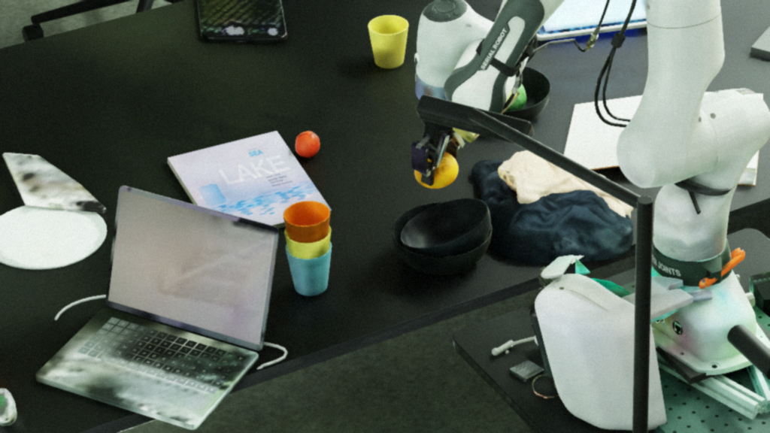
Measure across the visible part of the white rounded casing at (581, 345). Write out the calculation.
Real span ≈ 24.7 cm
Edge pixels: (580, 418), (583, 264)
Span in the image = √((583 - 580)² + (418 - 264)²) = 154 px
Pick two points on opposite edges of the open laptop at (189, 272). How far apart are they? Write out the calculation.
Real span ≈ 21.0 cm
Edge pixels: (175, 326), (207, 208)
Span in the image = √((207 - 175)² + (326 - 208)²) = 122 px
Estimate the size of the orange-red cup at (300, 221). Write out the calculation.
Real span ≈ 7.4 cm
Edge pixels: (284, 221), (329, 221)
Span in the image = 329 - 284 = 45 px
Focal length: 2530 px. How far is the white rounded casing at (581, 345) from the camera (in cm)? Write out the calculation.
Distance from the camera = focal length · real span / span in the image = 2530 · 24.7 / 154 = 405.8 cm
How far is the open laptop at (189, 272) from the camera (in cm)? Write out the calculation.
Distance from the camera = focal length · real span / span in the image = 2530 · 21.0 / 122 = 435.5 cm
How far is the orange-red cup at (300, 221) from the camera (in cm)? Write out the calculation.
Distance from the camera = focal length · real span / span in the image = 2530 · 7.4 / 45 = 416.0 cm
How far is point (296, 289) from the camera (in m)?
4.233
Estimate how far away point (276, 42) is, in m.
4.952
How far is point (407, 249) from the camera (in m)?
4.224
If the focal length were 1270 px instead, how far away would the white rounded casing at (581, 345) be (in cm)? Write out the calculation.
Distance from the camera = focal length · real span / span in the image = 1270 · 24.7 / 154 = 203.7 cm
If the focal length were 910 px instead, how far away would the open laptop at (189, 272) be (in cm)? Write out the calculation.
Distance from the camera = focal length · real span / span in the image = 910 · 21.0 / 122 = 156.6 cm
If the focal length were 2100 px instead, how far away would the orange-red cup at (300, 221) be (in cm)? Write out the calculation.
Distance from the camera = focal length · real span / span in the image = 2100 · 7.4 / 45 = 345.3 cm
